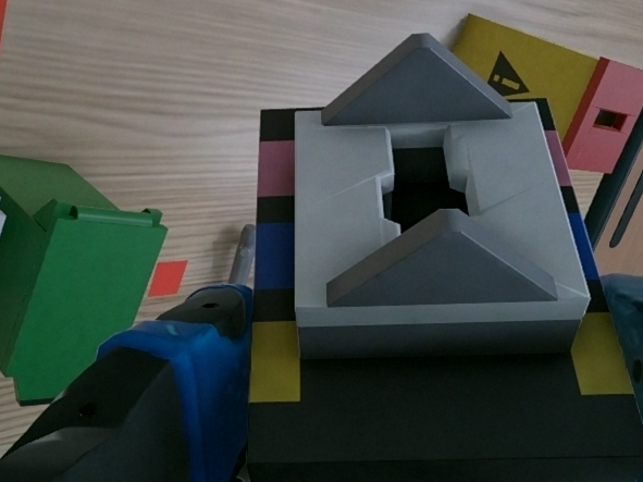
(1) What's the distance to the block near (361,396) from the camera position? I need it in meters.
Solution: 0.096 metres
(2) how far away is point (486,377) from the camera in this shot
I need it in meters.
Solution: 0.098 metres
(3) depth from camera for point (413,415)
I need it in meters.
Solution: 0.095 metres
